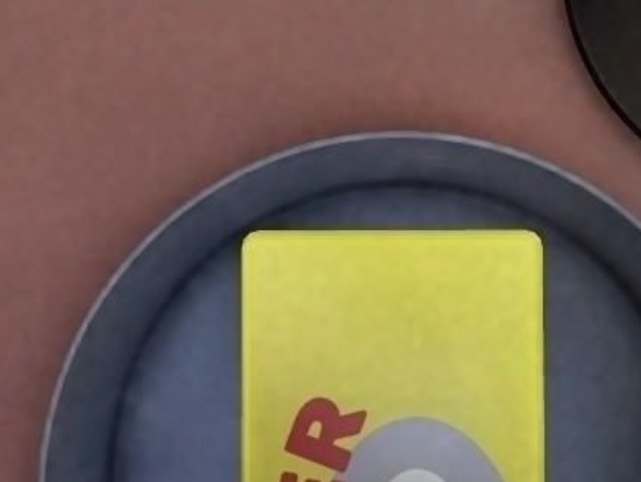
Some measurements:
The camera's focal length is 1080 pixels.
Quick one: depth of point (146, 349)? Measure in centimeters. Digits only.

21.2

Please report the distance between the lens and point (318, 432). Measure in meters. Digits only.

0.122

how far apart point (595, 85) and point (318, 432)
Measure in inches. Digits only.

4.9

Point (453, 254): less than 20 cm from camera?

yep

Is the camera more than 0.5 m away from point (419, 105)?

nope

